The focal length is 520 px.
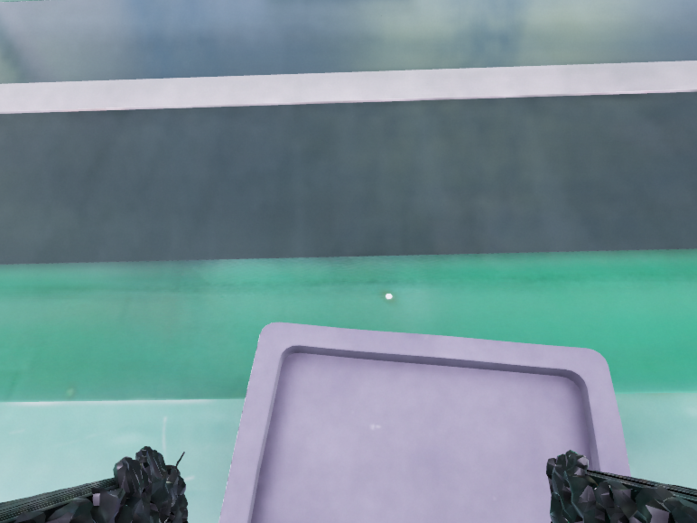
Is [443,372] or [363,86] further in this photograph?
[363,86]

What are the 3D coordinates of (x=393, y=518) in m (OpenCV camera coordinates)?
(0.018, 0.103, 0.211)

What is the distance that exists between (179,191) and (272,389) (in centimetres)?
25.0

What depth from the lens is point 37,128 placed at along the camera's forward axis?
47.9 cm

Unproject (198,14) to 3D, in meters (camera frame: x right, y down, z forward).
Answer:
(-0.175, -0.286, 0.591)

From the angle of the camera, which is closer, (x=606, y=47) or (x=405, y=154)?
(x=405, y=154)

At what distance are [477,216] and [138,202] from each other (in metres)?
0.27

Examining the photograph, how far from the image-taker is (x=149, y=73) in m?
0.53

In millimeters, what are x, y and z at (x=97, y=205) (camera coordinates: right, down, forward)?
(-207, -46, 420)

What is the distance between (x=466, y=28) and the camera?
1.839 feet

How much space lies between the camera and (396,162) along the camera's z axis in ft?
1.45

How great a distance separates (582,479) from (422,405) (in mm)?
173

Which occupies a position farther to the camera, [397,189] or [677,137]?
[677,137]

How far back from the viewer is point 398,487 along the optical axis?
8.56 inches

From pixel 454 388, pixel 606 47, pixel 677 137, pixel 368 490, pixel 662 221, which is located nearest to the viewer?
pixel 368 490

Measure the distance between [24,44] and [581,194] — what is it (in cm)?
59.6

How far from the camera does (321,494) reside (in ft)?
0.71

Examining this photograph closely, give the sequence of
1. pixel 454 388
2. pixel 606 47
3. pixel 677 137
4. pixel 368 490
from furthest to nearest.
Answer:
pixel 606 47, pixel 677 137, pixel 454 388, pixel 368 490

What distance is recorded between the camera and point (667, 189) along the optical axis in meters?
0.42

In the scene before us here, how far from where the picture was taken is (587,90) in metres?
0.49

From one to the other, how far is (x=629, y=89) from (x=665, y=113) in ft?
0.13

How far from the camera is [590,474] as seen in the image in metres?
0.07

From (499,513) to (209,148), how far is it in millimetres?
368
